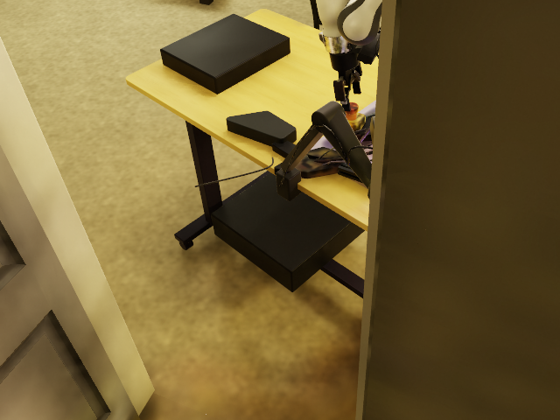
Guess how far pixel x=129, y=328 is from the lens. about 2.37 meters
Quick one: depth of pixel x=12, y=213? about 1.27 meters
What distance is there between pixel x=206, y=305 and pixel x=311, y=321? about 0.45 meters
Assess if pixel x=55, y=172 is at a larger distance from the camera than pixel x=311, y=321. no
